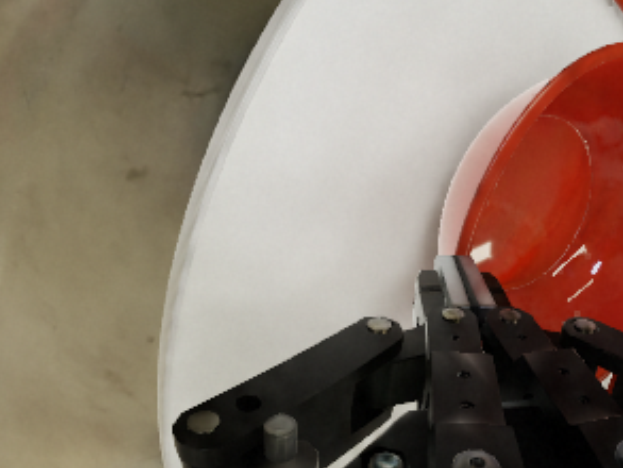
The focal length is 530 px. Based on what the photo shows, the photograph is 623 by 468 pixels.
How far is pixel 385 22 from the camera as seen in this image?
19.0 centimetres

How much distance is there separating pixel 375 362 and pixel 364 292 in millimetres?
120

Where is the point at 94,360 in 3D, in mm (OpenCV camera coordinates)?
(-430, 259, 982)

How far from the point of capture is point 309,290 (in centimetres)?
22.0

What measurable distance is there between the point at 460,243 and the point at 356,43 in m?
0.085

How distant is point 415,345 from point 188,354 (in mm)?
119

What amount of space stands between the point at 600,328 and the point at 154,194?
2.874 feet

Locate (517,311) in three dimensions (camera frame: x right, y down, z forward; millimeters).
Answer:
(51, 20, 124)

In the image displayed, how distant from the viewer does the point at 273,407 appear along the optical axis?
9.3cm

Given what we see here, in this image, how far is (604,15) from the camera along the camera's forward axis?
0.741 feet

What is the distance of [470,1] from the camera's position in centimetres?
19.8

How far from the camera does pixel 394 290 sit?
0.771 ft

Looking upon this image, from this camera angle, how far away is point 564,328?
0.377 ft

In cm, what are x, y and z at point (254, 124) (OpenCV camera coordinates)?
(-2.1, -3.9, 18.7)

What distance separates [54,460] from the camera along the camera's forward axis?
1.029 meters

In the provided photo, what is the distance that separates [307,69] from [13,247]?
33.86 inches

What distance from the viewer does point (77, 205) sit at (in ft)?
2.857
